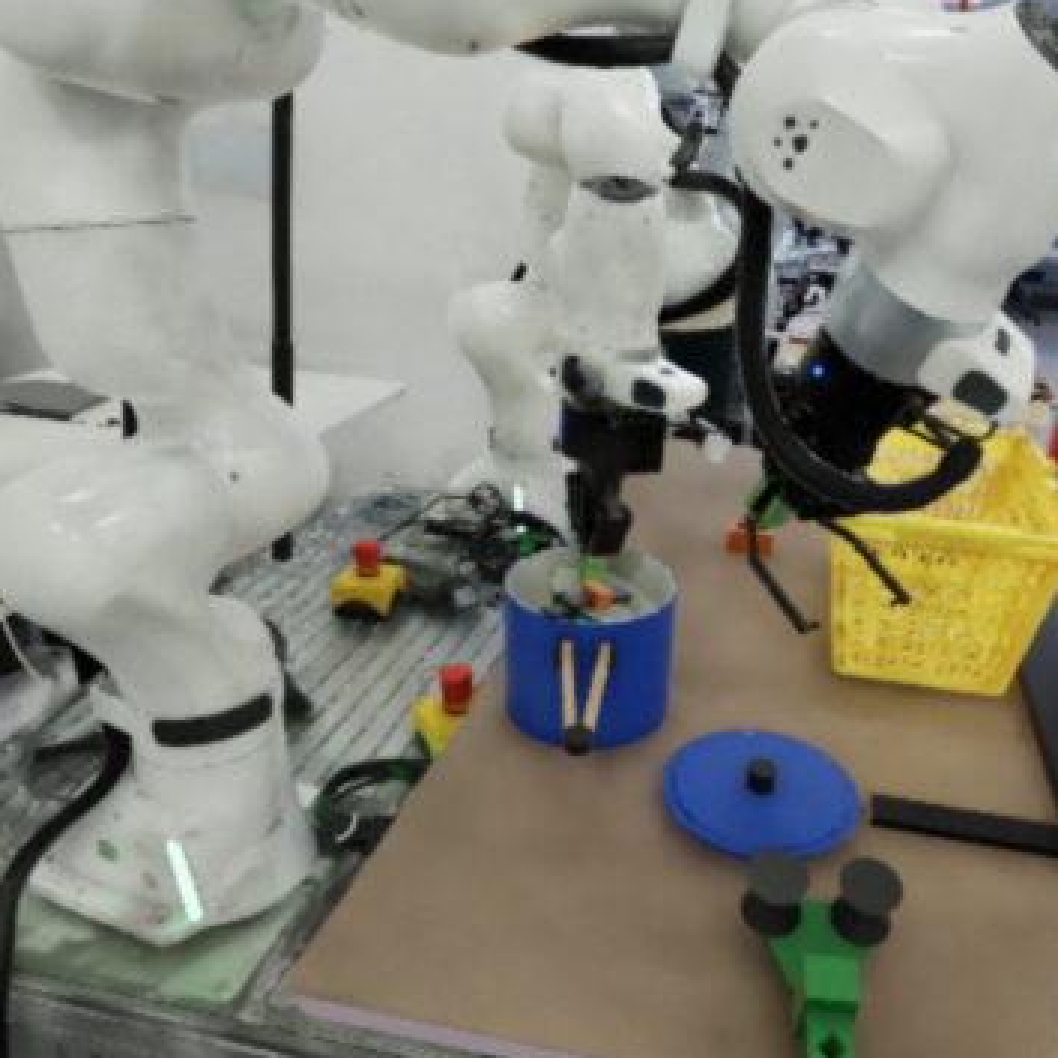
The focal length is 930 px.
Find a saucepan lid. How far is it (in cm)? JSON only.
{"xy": [811, 814], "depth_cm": 73.5}
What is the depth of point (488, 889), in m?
0.665
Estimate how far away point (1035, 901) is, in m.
0.687
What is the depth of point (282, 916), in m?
0.767
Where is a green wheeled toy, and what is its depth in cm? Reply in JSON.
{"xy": [832, 942], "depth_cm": 61.3}
